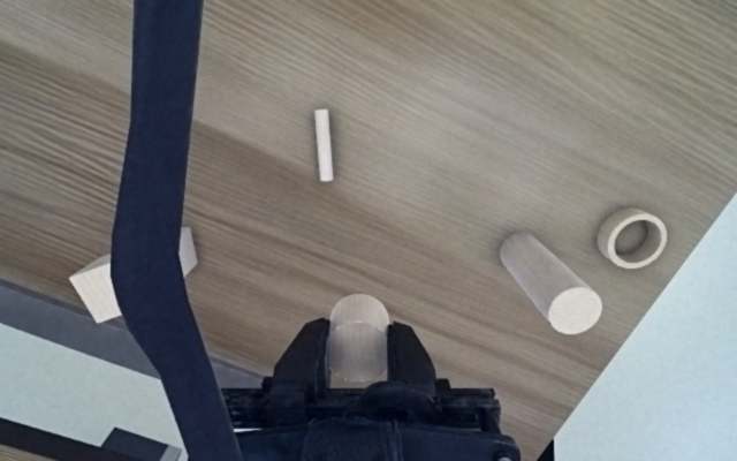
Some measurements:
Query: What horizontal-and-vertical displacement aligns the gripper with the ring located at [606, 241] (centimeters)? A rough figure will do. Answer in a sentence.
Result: Lining the jaws up with the ring requires a translation of 17 cm right and 1 cm up.
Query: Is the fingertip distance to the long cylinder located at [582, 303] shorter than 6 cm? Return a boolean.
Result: false
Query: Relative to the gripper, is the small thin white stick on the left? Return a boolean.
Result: true
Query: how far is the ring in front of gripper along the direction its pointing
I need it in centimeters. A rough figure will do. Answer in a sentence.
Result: Along the gripper's pointing direction, the ring lies ahead of the fingertips by 12 cm.
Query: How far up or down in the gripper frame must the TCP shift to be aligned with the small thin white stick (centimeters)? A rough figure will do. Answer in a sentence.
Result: The vertical component of the small thin white stick's offset from the gripper axis, in the wrist image, is 8 cm up.
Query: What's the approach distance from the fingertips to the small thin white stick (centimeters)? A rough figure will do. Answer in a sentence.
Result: For the fingertips to be even with the small thin white stick, the arm must advance 12 cm.
